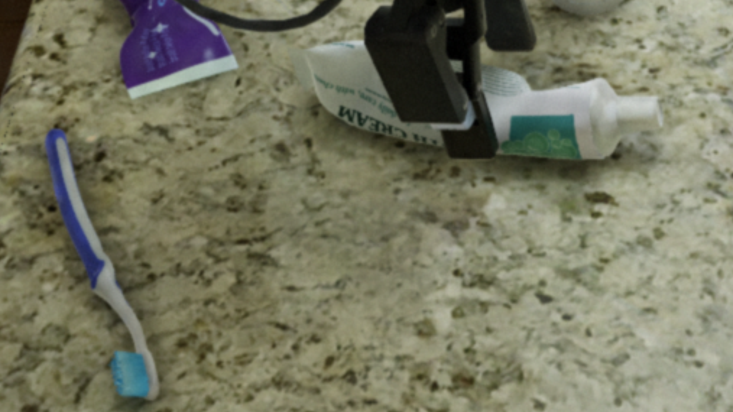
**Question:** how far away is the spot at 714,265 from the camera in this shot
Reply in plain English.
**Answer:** I'd say 0.999 metres.

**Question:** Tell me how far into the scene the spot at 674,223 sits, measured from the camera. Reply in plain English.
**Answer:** 1.021 metres or so.

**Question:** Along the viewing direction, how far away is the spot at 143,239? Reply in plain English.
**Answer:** Looks like 1.042 metres.

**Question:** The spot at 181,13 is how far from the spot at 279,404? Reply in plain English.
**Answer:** approx 0.254 metres

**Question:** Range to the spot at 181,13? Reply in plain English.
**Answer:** It's 1.142 metres away.

